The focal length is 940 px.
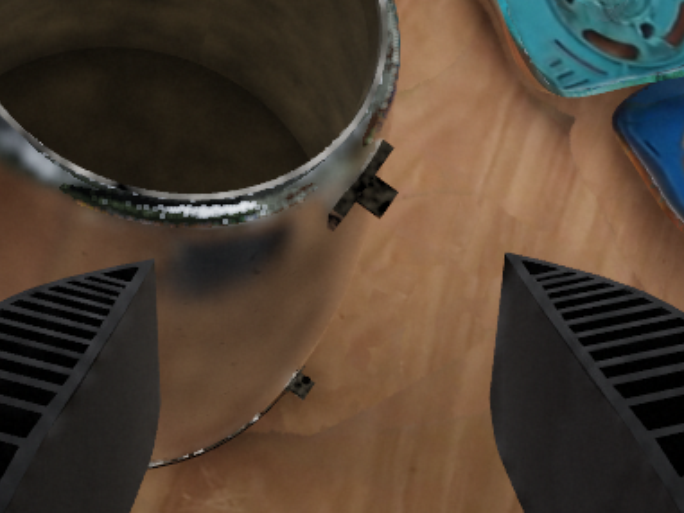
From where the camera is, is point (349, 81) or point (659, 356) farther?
point (349, 81)

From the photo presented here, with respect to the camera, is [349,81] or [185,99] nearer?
[349,81]

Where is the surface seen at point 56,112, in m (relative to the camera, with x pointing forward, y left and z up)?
(0.344, 0.106, 0.053)

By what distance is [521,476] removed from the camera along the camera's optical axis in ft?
0.392

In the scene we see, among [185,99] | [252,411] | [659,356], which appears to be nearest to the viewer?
[659,356]

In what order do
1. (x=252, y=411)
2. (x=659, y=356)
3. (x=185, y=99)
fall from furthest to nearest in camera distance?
(x=185, y=99) → (x=252, y=411) → (x=659, y=356)

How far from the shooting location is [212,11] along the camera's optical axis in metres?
0.325

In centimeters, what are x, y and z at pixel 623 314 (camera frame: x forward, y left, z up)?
(11.1, -3.3, -0.7)

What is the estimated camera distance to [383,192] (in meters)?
0.213

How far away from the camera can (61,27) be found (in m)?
0.332

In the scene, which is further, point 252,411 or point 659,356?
point 252,411

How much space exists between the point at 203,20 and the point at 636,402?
0.272 metres

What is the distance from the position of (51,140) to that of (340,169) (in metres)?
0.180

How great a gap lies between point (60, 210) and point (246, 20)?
0.515 ft

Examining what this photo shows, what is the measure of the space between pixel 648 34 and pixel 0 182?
13.81 inches

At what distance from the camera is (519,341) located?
121 mm

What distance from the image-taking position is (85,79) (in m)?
0.351

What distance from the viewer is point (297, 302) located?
0.779 feet

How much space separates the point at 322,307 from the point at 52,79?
0.155 m

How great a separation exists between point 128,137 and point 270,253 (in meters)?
0.165

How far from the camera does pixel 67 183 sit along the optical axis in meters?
0.178

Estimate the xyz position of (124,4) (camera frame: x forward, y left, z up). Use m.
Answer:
(0.326, 0.076, 0.088)

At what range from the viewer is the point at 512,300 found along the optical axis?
12.4 centimetres
